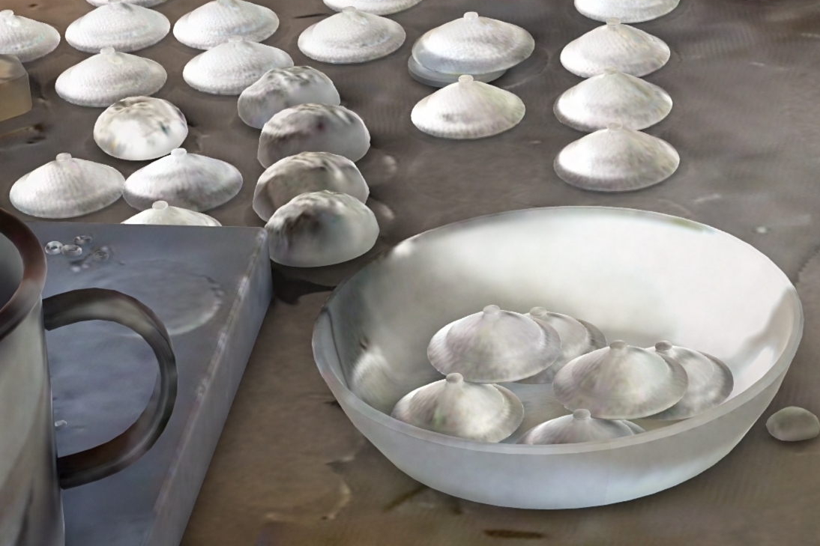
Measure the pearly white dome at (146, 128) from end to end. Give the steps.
Actual size ≈ 2.4 cm
Endpoints: (94, 128), (187, 128)
Size in pixels = 187 − 94 = 93 px
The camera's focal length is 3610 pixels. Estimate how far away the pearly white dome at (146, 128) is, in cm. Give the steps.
Depth = focal length × actual size ÷ size in pixels = 3610 × 2.4 ÷ 93 = 93.2 cm
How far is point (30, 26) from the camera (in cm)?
97.0
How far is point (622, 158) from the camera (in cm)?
87.8
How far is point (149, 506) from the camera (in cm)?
72.7
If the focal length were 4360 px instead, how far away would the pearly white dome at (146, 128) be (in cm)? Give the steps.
Depth = focal length × actual size ÷ size in pixels = 4360 × 2.4 ÷ 93 = 112.5 cm
